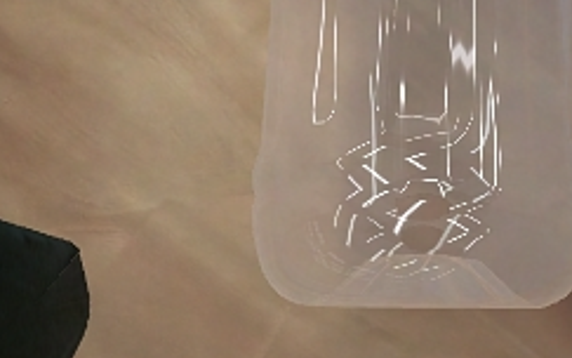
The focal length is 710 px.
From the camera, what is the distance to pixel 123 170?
17.4 centimetres

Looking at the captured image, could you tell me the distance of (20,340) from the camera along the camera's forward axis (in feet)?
0.292

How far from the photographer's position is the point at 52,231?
17.5cm

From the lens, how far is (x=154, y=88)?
177 millimetres

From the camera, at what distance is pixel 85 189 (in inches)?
6.89

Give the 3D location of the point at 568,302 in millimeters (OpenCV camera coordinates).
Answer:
(61, 27, 149)

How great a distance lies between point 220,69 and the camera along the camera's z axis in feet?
0.572

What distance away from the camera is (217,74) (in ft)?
0.572

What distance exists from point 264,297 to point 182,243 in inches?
0.90

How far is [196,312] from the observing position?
0.165 meters

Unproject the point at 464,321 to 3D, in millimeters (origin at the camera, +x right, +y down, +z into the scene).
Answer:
(39, 31, 152)

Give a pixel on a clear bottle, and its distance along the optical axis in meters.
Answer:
[427,154], 0.100 meters
